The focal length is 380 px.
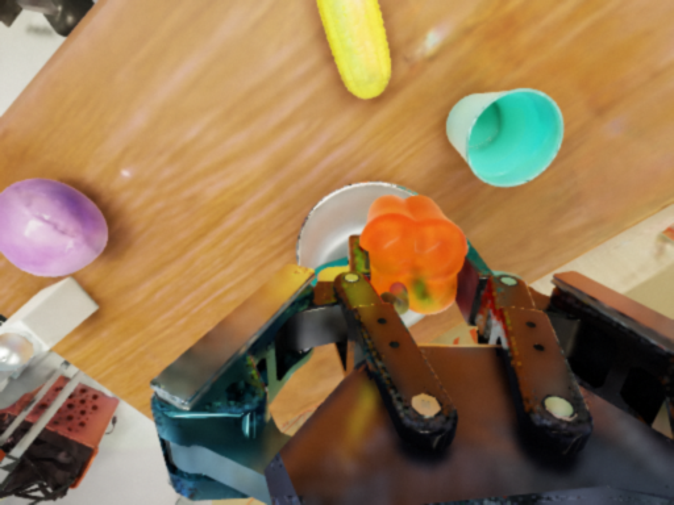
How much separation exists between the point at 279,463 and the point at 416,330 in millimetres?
281

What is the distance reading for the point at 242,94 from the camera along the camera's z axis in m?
0.250

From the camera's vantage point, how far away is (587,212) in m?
0.285

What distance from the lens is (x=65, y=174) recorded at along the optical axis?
275 mm

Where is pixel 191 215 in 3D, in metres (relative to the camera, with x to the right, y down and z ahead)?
(-0.112, -0.029, 0.288)

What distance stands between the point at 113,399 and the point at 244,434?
5.417 feet

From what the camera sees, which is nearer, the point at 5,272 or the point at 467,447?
the point at 467,447

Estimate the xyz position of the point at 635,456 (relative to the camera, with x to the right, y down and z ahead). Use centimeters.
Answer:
(5.5, 3.8, 6.9)

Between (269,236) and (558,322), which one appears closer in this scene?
(558,322)

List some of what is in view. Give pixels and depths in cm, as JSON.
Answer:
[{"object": "bell pepper", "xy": [436, 246], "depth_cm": 14.1}, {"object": "purple ball", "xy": [41, 208], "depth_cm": 23.5}, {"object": "white block", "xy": [45, 324], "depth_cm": 27.7}, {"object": "yellow corn", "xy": [352, 42], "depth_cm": 20.9}, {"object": "turquoise cup", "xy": [521, 130], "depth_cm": 23.1}]

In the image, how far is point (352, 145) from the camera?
264mm

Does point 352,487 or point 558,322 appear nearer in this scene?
point 352,487

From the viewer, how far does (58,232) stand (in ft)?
0.785

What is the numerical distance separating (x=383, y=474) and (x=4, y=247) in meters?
0.281

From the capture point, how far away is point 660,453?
0.071 meters

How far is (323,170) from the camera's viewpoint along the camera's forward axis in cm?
27.2

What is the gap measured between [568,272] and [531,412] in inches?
2.65

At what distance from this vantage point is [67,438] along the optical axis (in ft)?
4.113
